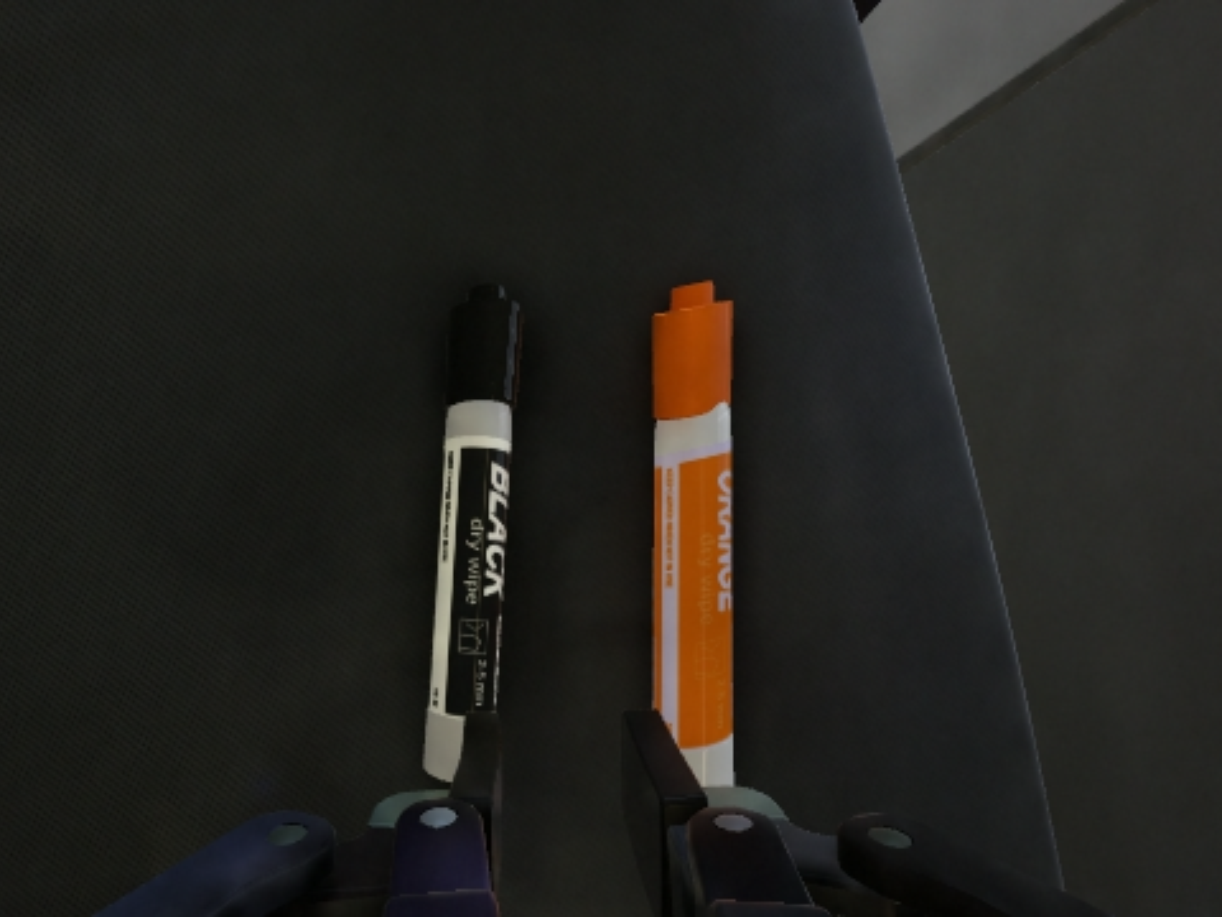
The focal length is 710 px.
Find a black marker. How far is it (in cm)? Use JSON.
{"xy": [484, 515], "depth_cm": 16.9}
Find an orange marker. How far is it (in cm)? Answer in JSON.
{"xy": [683, 538], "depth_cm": 17.4}
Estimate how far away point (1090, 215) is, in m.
0.29
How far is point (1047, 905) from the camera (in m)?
0.08
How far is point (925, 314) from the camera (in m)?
0.20
